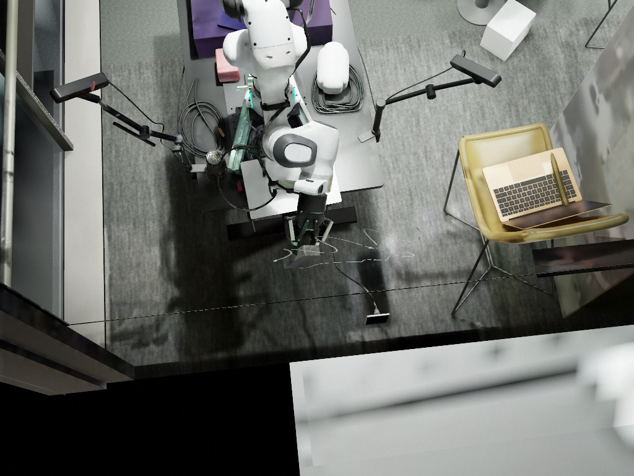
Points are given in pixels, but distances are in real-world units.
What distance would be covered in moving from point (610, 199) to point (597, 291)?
39.0cm

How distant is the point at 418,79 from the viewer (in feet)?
11.542

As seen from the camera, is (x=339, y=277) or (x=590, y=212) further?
(x=339, y=277)

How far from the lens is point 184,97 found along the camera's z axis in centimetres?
349.7

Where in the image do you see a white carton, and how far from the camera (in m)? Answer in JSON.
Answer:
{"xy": [508, 38], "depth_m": 3.389}

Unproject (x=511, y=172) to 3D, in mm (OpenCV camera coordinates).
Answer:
(690, -231, 2544)

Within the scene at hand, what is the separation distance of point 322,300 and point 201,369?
60.1 cm

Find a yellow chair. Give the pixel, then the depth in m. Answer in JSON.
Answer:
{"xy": [472, 152], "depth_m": 2.577}

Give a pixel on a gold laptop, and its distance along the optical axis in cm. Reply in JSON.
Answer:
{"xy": [535, 183], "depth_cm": 253.4}

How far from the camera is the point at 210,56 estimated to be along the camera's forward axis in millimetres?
2537

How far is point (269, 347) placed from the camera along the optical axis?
10.220 ft

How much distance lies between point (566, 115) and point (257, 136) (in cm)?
127.8

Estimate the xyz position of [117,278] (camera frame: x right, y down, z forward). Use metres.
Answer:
(-0.891, 0.182, 3.217)

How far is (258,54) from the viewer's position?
1.722m

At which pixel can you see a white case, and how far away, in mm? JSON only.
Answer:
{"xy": [331, 63], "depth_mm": 2418}

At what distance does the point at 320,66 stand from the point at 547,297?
1.506m

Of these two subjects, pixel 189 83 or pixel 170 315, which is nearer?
pixel 189 83

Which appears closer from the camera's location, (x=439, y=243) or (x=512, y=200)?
(x=512, y=200)

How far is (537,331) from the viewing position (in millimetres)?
3127

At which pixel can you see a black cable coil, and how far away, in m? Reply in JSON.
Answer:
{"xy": [331, 111], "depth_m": 2.469}

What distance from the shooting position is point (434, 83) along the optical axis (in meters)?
3.510

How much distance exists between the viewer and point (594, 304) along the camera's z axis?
2.879 metres
